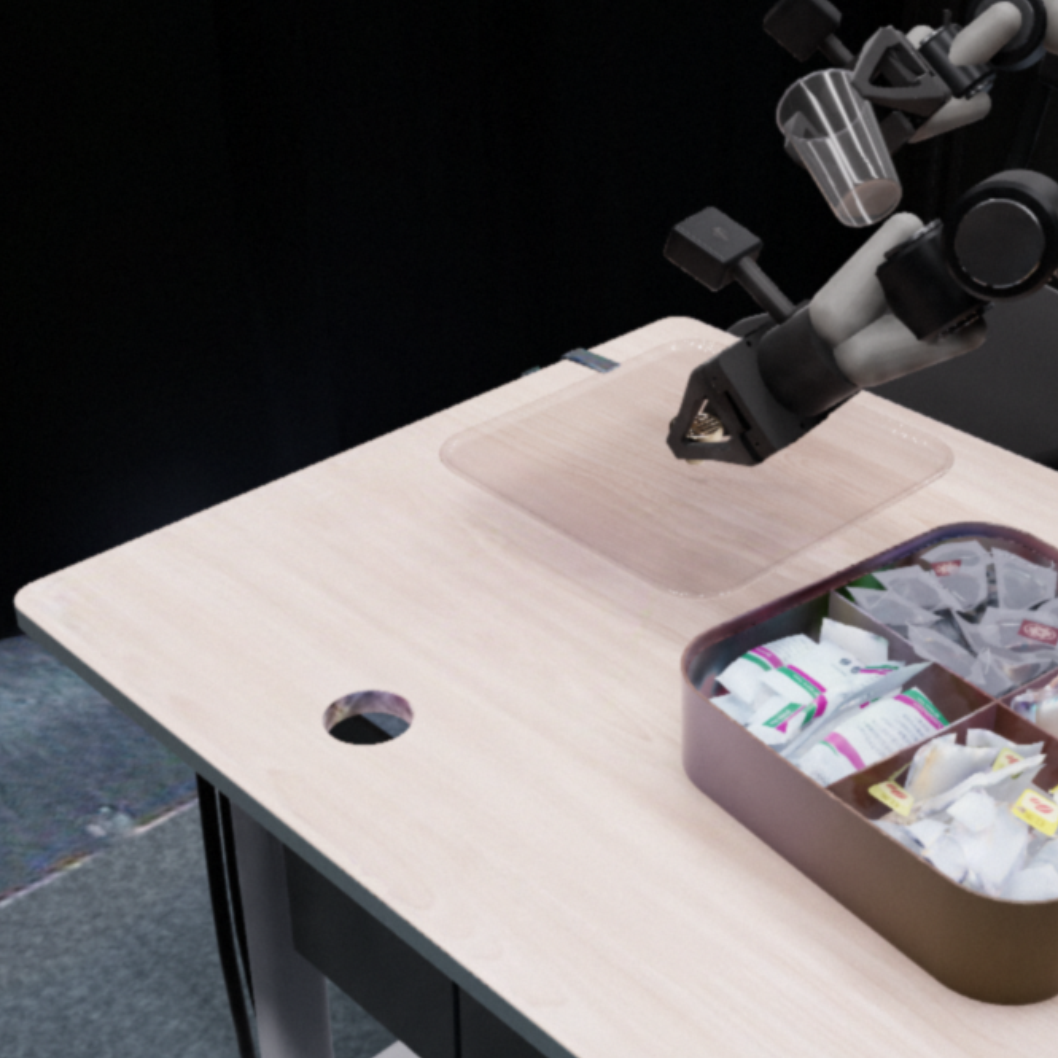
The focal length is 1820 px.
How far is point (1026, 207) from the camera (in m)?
0.941
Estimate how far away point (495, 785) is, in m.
0.960
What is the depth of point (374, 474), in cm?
124.2
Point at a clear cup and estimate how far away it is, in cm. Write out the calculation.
Location: (847, 151)
Endpoints: (802, 78), (885, 216)
Size in pixels = √((885 − 802)² + (216 − 78)²) = 161 px
Real size ≈ 11.0 cm
Depth = focal length × real size ÷ size in pixels = 1820 × 11.0 ÷ 161 = 124.3 cm
